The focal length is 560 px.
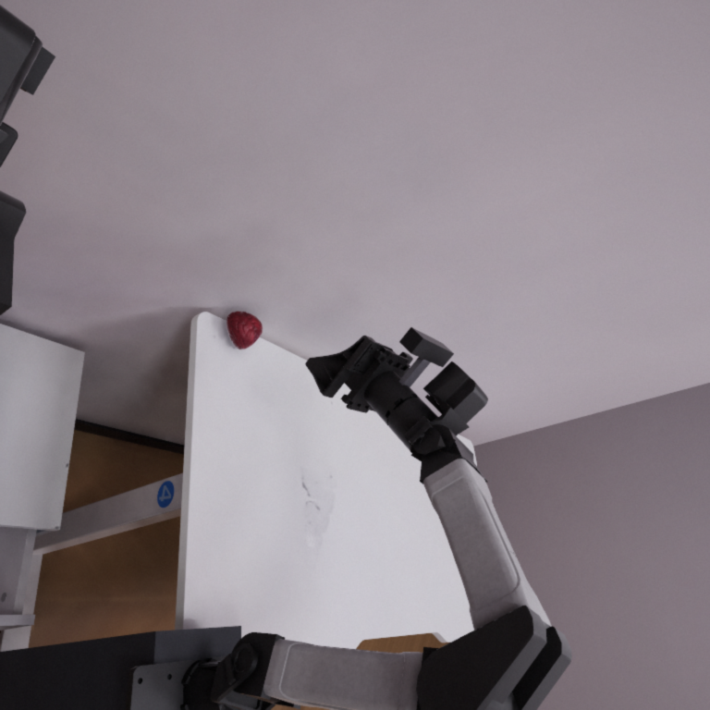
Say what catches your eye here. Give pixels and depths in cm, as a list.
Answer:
- red apple (239, 323): 102.8 cm

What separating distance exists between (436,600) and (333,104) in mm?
1170

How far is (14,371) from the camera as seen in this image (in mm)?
994

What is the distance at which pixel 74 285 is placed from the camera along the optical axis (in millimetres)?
962

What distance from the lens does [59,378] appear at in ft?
3.475

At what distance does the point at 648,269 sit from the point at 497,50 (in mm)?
628

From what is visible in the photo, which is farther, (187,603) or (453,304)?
(453,304)

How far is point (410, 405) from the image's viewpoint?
28.54 inches

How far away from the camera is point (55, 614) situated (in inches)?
52.92

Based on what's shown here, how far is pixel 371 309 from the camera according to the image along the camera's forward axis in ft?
3.681

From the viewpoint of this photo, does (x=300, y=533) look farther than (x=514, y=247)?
Yes

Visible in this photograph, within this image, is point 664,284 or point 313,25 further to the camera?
point 664,284

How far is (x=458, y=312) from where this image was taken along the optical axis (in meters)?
1.163

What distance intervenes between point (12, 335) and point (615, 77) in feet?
3.407

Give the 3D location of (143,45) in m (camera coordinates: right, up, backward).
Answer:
(-0.225, 0.329, -0.596)

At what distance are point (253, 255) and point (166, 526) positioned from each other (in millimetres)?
1081

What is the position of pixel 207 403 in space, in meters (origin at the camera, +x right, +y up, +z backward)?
(-0.255, -0.084, -0.969)

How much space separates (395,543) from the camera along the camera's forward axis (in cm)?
131.2
